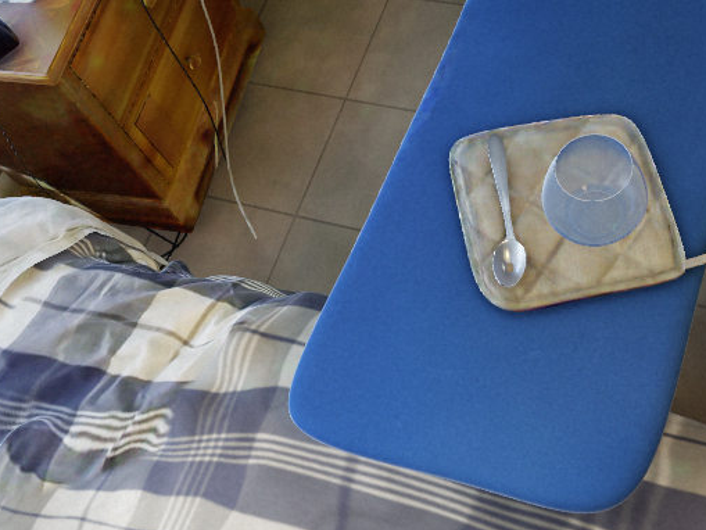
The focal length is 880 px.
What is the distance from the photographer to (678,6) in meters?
0.96

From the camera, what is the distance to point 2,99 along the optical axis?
1734 mm

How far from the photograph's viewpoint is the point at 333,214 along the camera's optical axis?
2.01 m

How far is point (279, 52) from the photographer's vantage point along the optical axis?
7.410 ft

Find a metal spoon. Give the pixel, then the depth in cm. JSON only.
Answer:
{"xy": [501, 274], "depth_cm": 87.4}

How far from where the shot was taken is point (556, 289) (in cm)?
86.0

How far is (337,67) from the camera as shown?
2190mm

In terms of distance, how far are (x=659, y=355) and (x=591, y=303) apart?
0.268 ft

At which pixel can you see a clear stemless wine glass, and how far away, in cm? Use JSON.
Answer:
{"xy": [604, 193], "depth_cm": 87.9}

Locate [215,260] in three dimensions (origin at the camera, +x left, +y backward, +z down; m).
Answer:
(0.311, -2.034, -0.011)

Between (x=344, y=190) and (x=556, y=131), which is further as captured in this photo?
(x=344, y=190)

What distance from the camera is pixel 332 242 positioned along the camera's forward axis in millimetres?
1978

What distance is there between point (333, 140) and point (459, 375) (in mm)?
1311

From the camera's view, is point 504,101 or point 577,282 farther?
point 504,101

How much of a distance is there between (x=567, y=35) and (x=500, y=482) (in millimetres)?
502

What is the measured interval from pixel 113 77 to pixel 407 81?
0.71 metres

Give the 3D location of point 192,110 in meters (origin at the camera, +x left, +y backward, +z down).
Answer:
(0.366, -2.036, -0.353)

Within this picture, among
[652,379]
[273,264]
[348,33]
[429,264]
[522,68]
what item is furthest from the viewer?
[348,33]

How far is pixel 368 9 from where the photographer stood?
7.378 feet
